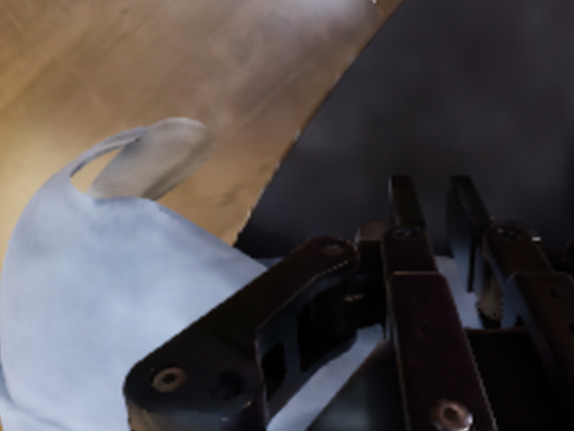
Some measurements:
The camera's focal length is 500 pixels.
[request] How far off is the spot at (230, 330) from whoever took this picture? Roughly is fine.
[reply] about 4 inches
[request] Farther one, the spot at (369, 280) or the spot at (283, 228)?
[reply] the spot at (283, 228)
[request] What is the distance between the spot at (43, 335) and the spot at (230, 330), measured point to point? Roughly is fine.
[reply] about 6 inches
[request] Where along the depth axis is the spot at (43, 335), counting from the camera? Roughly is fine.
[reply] about 9 inches
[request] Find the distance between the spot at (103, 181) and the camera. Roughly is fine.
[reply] about 11 inches
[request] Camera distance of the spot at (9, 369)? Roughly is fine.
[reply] about 9 inches
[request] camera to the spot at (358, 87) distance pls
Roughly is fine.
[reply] about 7 inches
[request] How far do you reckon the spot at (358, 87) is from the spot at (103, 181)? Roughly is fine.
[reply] about 7 inches
